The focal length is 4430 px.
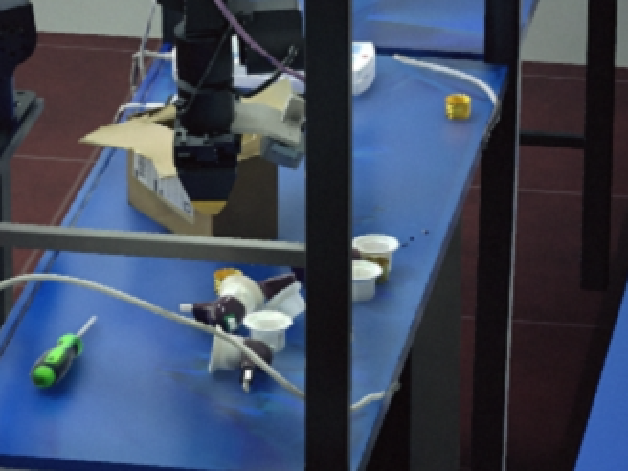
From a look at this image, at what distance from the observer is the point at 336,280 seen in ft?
13.106

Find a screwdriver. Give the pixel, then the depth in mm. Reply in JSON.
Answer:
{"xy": [73, 347], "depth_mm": 4341}

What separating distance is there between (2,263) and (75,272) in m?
0.366

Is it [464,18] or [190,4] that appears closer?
[190,4]

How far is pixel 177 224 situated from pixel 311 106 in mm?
733

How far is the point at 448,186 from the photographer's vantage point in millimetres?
4780

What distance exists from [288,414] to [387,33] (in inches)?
42.10

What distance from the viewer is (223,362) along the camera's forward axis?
4310 millimetres

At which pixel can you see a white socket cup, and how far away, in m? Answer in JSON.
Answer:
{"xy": [261, 324], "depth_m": 4.393}

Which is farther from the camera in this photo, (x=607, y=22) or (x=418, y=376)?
(x=607, y=22)

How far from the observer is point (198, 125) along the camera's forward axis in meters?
4.399

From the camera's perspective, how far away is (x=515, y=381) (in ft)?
20.311

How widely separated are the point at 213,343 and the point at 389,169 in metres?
0.546

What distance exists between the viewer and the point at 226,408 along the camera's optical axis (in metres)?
4.254

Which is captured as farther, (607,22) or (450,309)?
(607,22)

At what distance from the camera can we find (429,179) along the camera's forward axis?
15.748 feet

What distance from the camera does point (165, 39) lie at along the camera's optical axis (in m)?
5.187

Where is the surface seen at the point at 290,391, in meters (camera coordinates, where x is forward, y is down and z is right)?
(4.134, 0.146, -0.022)

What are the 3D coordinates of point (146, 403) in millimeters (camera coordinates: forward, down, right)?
(4266, 161, -161)
